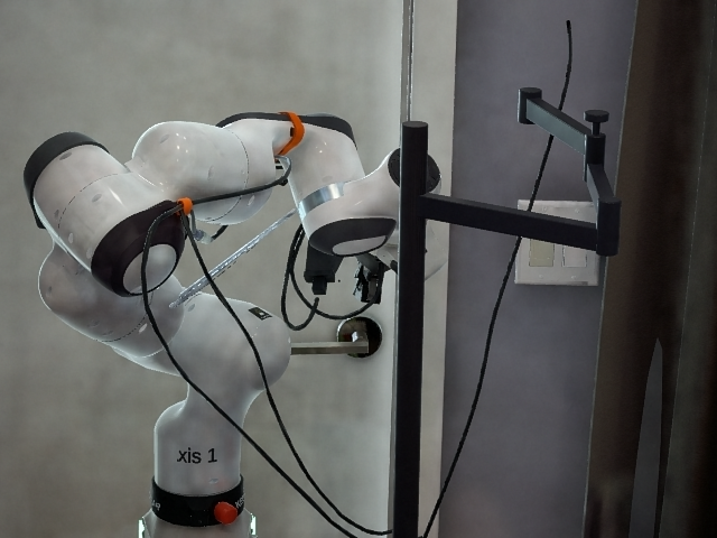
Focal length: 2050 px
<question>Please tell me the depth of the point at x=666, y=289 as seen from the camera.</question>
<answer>9.5 feet</answer>
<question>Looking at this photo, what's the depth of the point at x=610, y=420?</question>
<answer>9.6 feet</answer>
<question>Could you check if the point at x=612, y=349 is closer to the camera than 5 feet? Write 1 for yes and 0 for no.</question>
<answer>0</answer>
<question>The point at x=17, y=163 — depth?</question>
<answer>9.8 feet</answer>
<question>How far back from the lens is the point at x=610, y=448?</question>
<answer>9.7 feet</answer>
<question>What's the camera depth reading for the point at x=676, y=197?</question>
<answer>9.3 feet</answer>
